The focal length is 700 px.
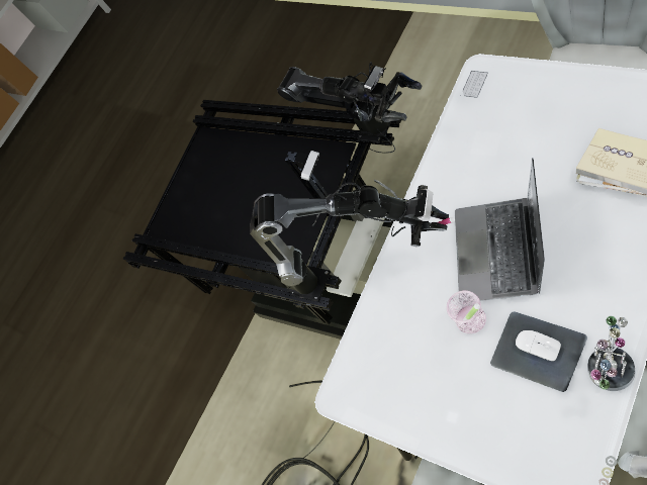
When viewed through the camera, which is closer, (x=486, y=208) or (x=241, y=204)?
(x=486, y=208)

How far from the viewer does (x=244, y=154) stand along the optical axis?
251.5cm

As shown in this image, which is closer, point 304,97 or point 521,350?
point 521,350

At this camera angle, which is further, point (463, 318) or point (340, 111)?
point (340, 111)

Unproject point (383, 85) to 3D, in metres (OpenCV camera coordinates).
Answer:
(0.176, -0.460, 2.051)

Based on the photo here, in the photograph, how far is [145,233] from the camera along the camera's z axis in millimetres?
2529

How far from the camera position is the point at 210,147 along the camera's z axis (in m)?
2.60

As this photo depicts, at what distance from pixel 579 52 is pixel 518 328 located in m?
1.18

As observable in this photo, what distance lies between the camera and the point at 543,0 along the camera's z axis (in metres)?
2.35

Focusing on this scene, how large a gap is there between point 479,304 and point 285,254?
0.54 meters

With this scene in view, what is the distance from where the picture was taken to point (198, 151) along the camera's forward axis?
261.1 cm

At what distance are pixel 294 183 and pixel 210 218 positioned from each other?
32.4 cm

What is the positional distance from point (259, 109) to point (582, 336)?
139.9 cm

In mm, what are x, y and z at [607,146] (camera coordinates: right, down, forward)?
(759, -258, 1876)

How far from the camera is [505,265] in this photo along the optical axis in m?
1.89

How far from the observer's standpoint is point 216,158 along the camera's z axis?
2558mm

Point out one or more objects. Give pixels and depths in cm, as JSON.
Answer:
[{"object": "open grey laptop", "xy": [512, 258], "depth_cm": 189.1}, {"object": "pink pen holder", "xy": [477, 319], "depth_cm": 185.6}, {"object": "thick yellow book", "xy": [630, 157], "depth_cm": 183.7}, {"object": "white computer mouse", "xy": [551, 350], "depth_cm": 172.8}]

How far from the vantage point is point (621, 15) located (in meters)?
2.35
